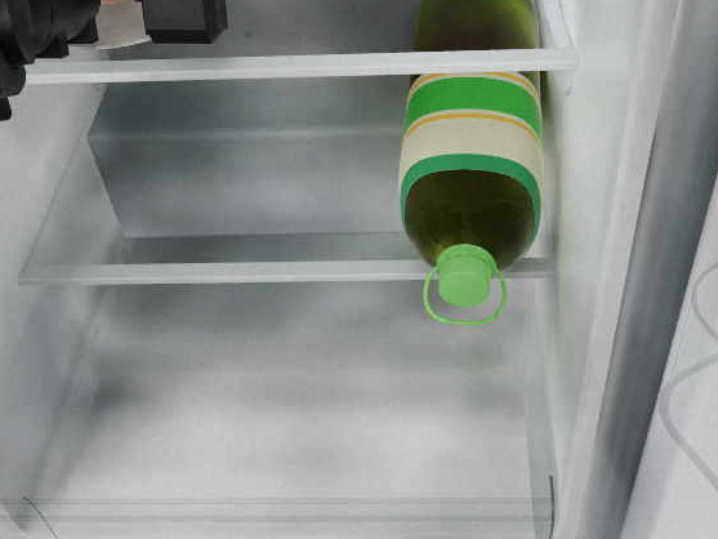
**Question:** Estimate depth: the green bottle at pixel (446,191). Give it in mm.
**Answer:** About 594 millimeters.

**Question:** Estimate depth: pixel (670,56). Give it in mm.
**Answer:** About 351 millimeters.

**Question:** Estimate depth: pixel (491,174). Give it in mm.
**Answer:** About 594 millimeters.

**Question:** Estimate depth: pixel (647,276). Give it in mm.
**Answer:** About 416 millimeters.

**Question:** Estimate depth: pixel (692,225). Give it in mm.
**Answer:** About 365 millimeters.

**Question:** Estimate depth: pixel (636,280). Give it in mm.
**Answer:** About 429 millimeters.

